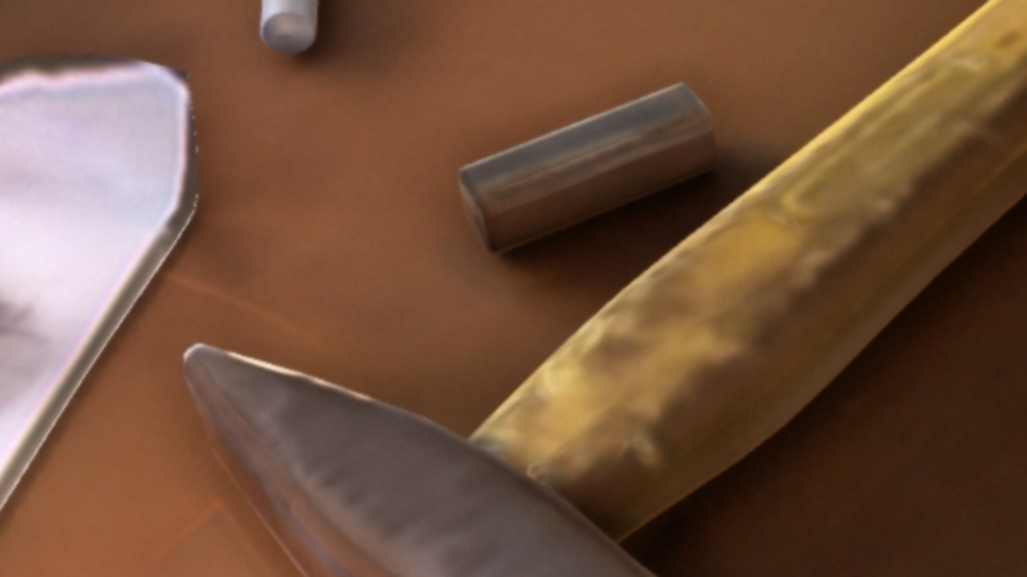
Need to know how long the short grey metal cylinder near (x=642, y=138) is before moving on. Use mm. Answer: That's around 42 mm.
Does the short grey metal cylinder near (x=642, y=138) stretch wider than 29 mm? Answer: No
Distance, the short grey metal cylinder near (x=642, y=138) to the yellow handled hammer near (x=721, y=339) (mm)? Answer: Looks like 61 mm.
